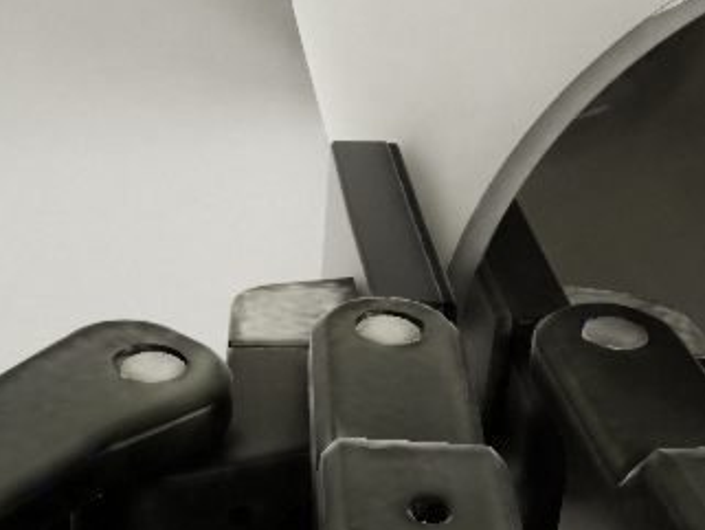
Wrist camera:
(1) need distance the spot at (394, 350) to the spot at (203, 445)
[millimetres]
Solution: 17 mm
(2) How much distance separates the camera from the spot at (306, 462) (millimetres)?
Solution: 125 mm
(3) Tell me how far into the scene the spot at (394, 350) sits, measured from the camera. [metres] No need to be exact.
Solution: 0.13 m
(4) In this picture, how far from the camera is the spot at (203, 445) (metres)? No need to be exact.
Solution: 0.12 m
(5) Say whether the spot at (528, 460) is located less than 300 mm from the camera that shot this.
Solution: Yes
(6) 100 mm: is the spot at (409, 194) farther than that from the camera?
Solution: Yes
